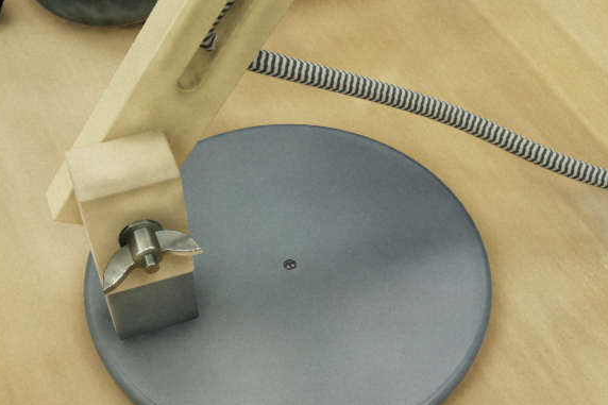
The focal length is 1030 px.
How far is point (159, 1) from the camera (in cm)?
28.3
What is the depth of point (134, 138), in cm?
30.3
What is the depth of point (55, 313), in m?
0.37
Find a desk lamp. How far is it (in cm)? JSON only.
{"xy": [343, 352], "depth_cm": 35.7}
